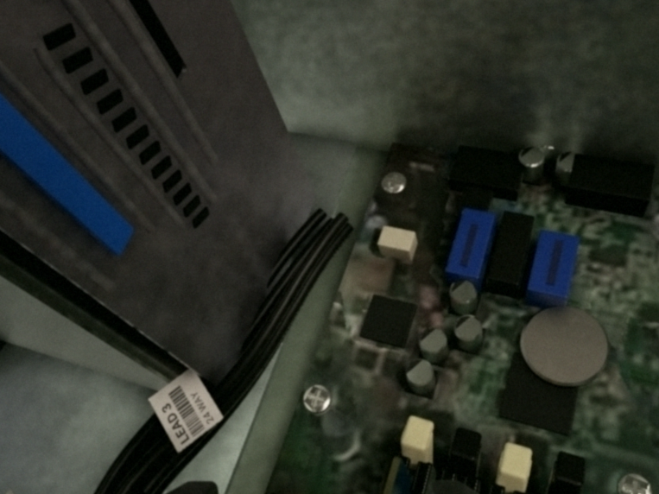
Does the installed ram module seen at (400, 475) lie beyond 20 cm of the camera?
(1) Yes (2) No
(2)

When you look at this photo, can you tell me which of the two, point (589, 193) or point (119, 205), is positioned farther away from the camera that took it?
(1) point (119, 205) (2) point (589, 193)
(2)

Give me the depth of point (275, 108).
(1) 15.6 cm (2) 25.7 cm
(1)

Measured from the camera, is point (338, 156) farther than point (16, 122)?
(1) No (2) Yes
(2)

